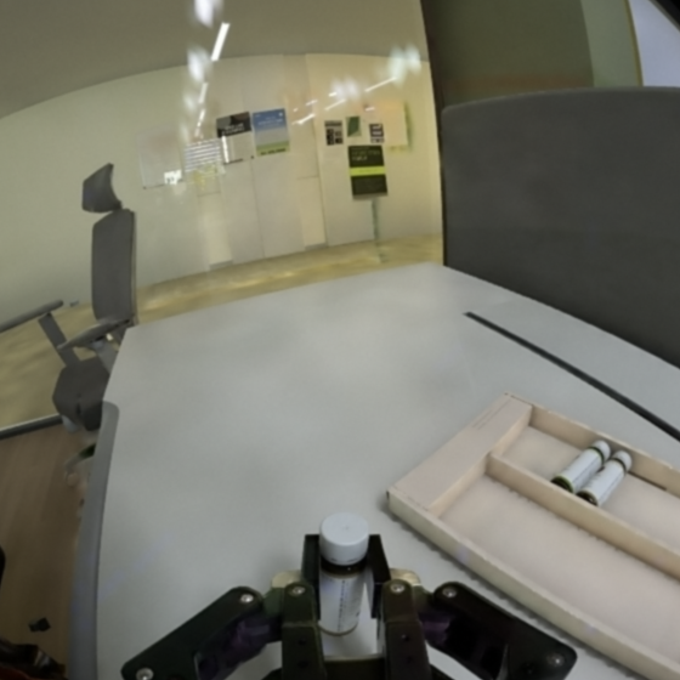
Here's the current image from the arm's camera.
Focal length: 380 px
- spatial distance the chair at [88, 398] to the white bottle at [591, 488]: 1.273 m
- the chair at [88, 398] z distance from camera: 1.012 m
- depth reading for the white bottle at [591, 488]: 0.236 m
- depth of the surface at [136, 411]: 0.440 m
- the surface at [299, 506] range from camera: 0.293 m
- the surface at [208, 319] distance from the surface at [299, 506]: 0.518 m
- the surface at [39, 472] to the surface at [463, 659] dist: 1.912 m
- depth of the surface at [57, 656]: 0.565 m
